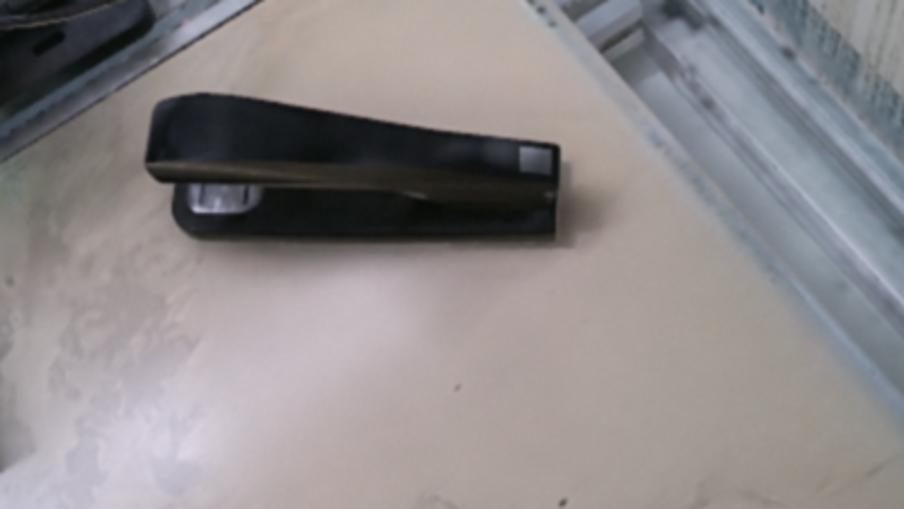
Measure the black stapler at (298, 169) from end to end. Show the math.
Physical span ≈ 15.1 cm
Endpoints: (144, 165), (559, 177)
Apparent span = √((559 − 144)² + (177 − 165)²) = 415 px
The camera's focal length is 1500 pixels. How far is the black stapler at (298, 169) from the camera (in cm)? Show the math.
Distance from the camera = focal length × physical span / apparent span = 1500 × 15.1 / 415 = 54.6 cm
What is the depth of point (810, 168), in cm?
61.2
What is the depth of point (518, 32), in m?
0.609
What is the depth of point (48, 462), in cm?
56.6
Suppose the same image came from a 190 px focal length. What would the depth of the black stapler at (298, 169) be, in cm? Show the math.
Distance from the camera = focal length × physical span / apparent span = 190 × 15.1 / 415 = 6.9 cm
